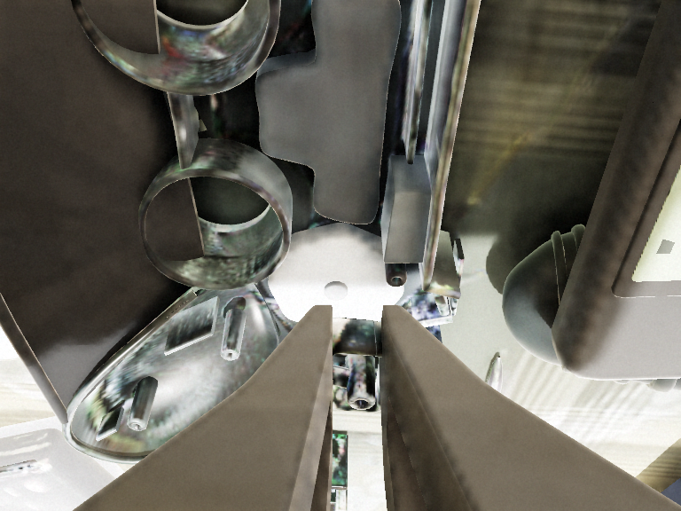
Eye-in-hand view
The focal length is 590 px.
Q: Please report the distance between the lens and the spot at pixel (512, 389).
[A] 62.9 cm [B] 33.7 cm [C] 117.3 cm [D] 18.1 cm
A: D
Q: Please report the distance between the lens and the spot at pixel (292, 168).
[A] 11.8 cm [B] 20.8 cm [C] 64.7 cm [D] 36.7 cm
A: A
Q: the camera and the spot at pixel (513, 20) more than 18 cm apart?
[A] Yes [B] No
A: B
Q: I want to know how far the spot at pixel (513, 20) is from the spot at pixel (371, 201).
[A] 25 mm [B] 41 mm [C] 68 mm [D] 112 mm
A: B
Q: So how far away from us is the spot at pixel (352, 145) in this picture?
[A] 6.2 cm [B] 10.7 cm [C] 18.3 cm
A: B
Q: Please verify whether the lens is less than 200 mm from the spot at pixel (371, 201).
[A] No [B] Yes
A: B
